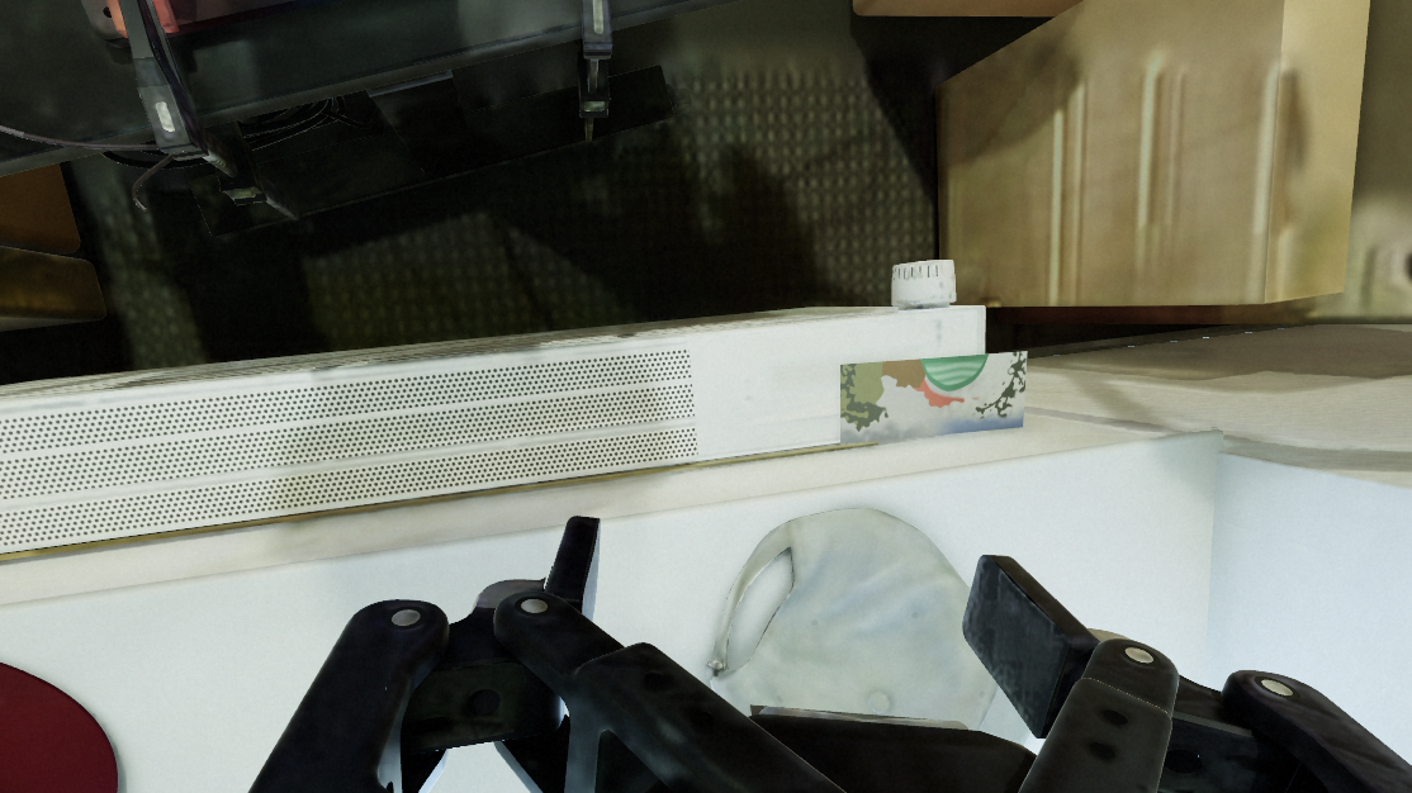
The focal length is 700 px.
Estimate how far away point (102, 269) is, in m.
1.040
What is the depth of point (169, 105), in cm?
36.4
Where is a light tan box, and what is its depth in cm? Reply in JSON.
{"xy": [1176, 152], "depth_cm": 80.8}
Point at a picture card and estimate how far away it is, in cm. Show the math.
Pixel: (995, 403)
Opposite edges: (930, 358), (936, 435)
Span in pixels = √((936 − 930)² + (435 − 358)²) = 77 px
True span ≈ 7.6 cm
Depth = focal length × true span ÷ span in pixels = 700 × 7.6 ÷ 77 = 69.1 cm
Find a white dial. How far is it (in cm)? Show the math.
Pixel: (909, 288)
Opposite edges: (892, 285), (955, 285)
Span in pixels = 955 − 892 = 63 px
True span ≈ 5.9 cm
Depth = focal length × true span ÷ span in pixels = 700 × 5.9 ÷ 63 = 65.6 cm
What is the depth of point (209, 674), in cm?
42.8
